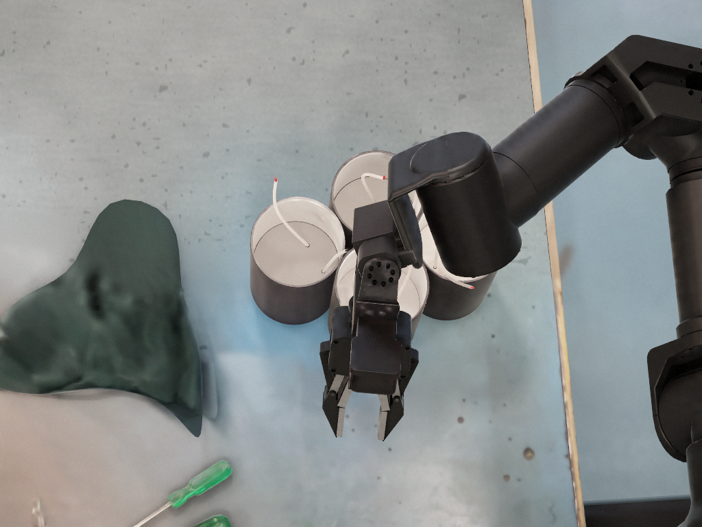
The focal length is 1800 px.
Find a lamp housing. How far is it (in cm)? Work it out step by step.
Position in the image: (303, 272)
Opposite edges: (250, 240), (336, 269)
Size in pixels = sqrt((336 - 250)^2 + (269 - 240)^2) = 91 px
True size: about 10.0 cm
Distance = focal length * true size / size in pixels = 1800 * 10.0 / 91 = 197.8 cm
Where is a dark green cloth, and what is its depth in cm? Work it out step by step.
Position in the image: (127, 292)
Opposite edges: (97, 389), (143, 201)
Size in pixels = sqrt((143 - 97)^2 + (389 - 201)^2) = 194 px
True size: about 23.6 cm
Distance = focal length * true size / size in pixels = 1800 * 23.6 / 194 = 219.0 cm
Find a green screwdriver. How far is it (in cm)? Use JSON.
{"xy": [214, 471], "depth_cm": 204.3}
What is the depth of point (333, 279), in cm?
200.0
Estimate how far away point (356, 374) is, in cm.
162.4
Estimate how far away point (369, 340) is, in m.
1.65
